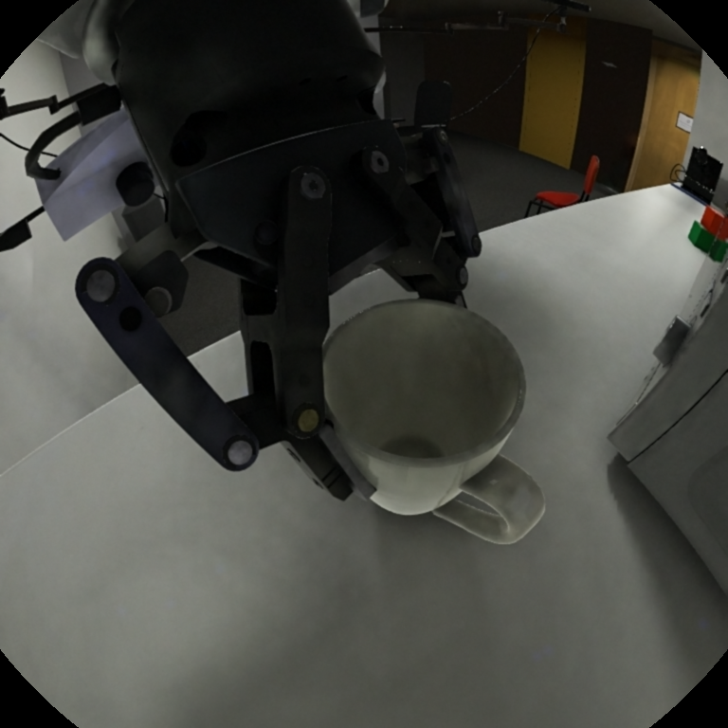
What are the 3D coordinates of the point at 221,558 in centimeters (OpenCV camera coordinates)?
(-8.7, 11.8, 15.5)

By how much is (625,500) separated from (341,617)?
0.645 ft

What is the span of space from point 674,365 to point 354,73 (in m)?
0.178

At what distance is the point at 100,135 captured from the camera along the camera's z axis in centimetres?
7.0

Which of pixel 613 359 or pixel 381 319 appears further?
pixel 613 359

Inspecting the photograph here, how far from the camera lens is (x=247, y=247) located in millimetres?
65

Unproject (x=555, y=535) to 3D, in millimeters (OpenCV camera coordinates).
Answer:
(116, 104, 149)

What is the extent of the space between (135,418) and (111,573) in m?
0.133

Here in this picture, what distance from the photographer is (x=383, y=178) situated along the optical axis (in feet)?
0.259

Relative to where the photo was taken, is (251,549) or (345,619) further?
(251,549)

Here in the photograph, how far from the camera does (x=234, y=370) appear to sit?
0.825 ft

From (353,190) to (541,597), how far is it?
0.702ft

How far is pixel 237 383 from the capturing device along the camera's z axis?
9.53 inches

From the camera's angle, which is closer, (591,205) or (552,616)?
(552,616)

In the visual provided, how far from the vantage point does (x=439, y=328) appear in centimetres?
13.1

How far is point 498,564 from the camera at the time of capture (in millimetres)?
145

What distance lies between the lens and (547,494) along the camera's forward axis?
0.167 m
